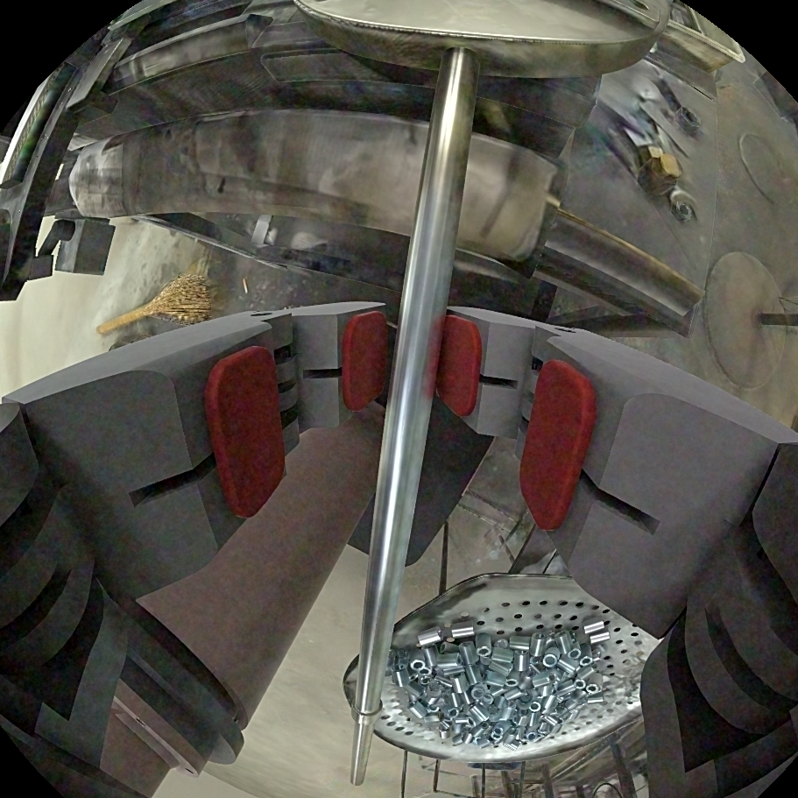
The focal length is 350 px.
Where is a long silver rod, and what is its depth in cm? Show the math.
Pixel: (399, 462)
Edge pixels: (385, 412), (429, 419)
Apparent size = √((429 − 385)² + (419 − 412)²) = 45 px
True size ≈ 1.5 cm
Depth = focal length × true size / apparent size = 350 × 1.5 / 45 = 11.7 cm
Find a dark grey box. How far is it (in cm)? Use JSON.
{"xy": [75, 251], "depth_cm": 30.7}
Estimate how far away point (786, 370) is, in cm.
74.4
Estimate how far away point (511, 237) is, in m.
0.201
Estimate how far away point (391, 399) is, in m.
0.117
